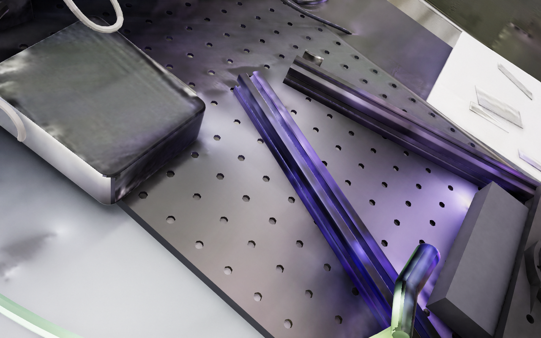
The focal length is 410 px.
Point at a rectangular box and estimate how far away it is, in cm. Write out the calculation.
Position in the image: (109, 99)
Edge pixels: (23, 50), (167, 162)
Span in the image = √((167 − 23)² + (162 − 50)²) = 182 px
True span ≈ 11.5 cm
Distance from the camera = focal length × true span / span in the image = 410 × 11.5 / 182 = 25.9 cm
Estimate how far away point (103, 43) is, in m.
0.291
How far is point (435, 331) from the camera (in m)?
0.266
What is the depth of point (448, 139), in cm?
38.3
